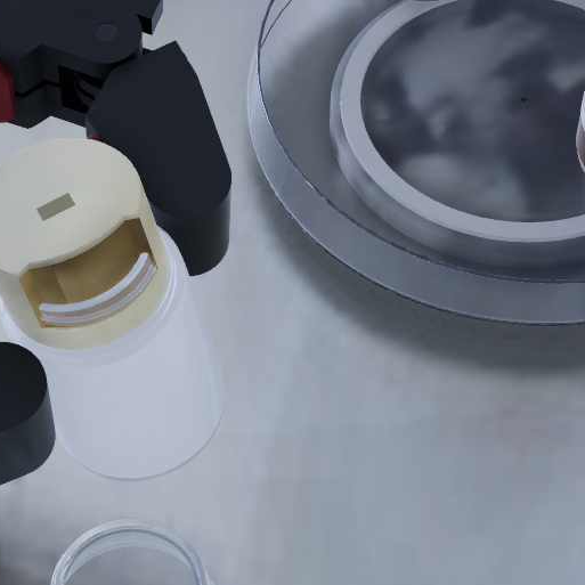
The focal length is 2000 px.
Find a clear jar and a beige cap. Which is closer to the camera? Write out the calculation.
Clear jar: pixel (108, 570), depth ≈ 63.7 cm
Beige cap: pixel (35, 205), depth ≈ 52.6 cm
Comparison: 52.6 < 63.7
Answer: beige cap
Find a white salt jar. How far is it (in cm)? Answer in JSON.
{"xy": [168, 397], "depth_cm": 56.1}
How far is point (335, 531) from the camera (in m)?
0.70
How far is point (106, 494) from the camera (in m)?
0.71
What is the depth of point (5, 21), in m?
0.58
